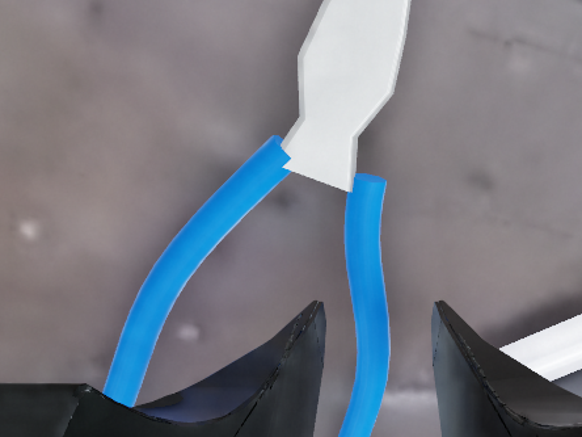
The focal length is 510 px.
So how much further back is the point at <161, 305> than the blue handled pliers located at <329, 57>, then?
about 29 millimetres
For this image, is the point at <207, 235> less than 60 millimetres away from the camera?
no
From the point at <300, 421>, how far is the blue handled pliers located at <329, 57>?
about 88 millimetres
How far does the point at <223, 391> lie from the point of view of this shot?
about 84 millimetres
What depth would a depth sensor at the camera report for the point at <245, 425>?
about 76 millimetres
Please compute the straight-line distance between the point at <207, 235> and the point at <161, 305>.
about 27 millimetres
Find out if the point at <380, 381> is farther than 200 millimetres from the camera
no
